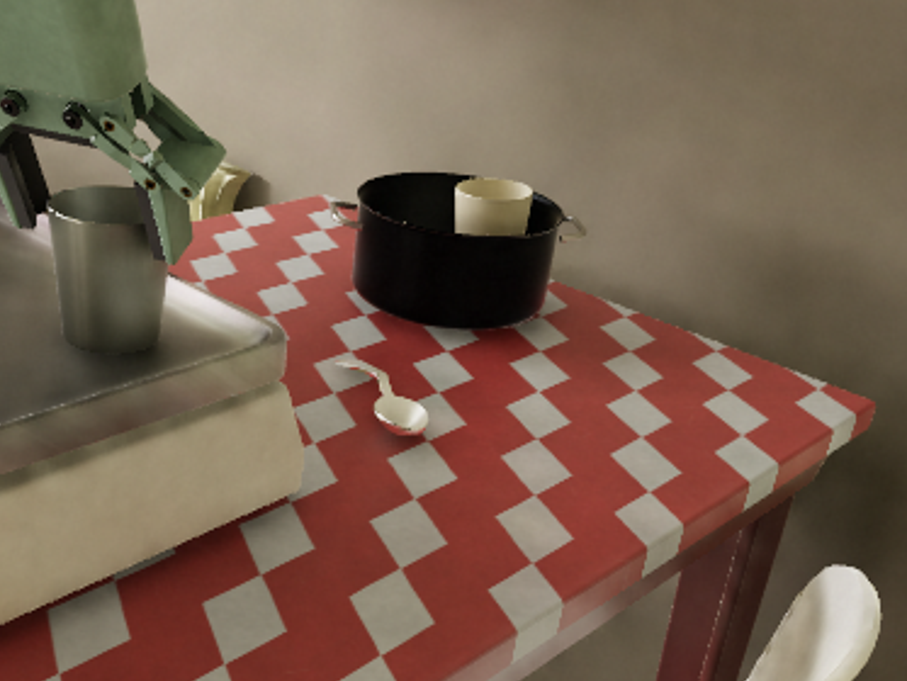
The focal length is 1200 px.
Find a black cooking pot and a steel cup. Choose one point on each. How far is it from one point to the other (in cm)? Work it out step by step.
Black cooking pot: pixel (407, 263), depth ≈ 96.4 cm
Steel cup: pixel (117, 280), depth ≈ 62.3 cm
Difference in the image plane ≈ 19.1 cm
Depth difference = 96.4 - 62.3 = 34.1 cm
Straight-line distance = sqrt(difference in the image plane^2 + depth difference^2) = sqrt(19.1^2 + 34.1^2) = 39.1 cm
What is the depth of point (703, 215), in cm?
108.1
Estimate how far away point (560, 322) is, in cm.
102.2
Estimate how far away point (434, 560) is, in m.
0.683
